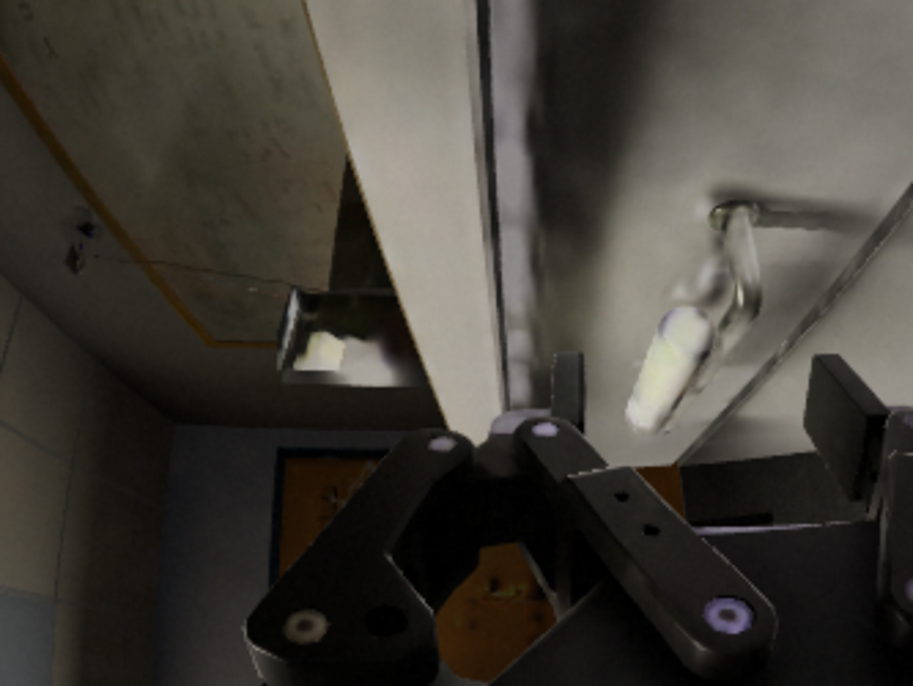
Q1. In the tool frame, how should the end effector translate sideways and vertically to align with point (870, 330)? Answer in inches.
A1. 4.2 inches right and 1.3 inches down

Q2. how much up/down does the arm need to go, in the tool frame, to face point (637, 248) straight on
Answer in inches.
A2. 0.9 inches up

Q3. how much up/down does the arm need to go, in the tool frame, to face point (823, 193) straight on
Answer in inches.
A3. 1.8 inches up

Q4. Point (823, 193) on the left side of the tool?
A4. No

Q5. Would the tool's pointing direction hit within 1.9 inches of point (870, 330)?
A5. No

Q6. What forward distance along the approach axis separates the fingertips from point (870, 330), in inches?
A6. ~4.9 inches

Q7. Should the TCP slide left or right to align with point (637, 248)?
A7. Left

